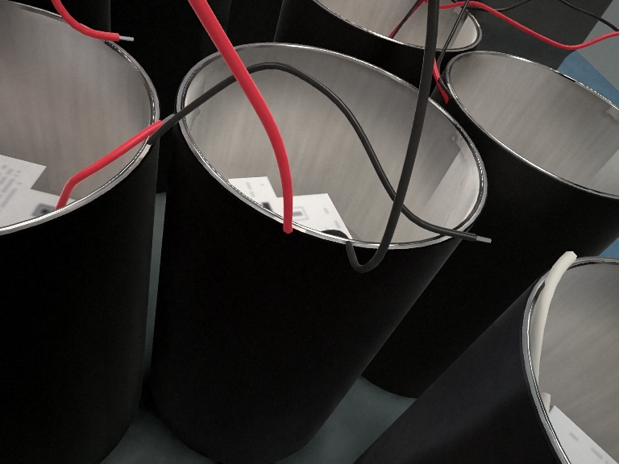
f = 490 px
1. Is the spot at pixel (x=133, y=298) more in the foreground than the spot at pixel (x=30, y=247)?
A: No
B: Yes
A
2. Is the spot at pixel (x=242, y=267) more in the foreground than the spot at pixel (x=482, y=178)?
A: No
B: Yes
B
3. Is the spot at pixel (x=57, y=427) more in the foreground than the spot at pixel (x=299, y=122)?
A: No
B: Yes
B
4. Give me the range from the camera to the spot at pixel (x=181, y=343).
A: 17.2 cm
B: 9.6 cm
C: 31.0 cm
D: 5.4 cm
A
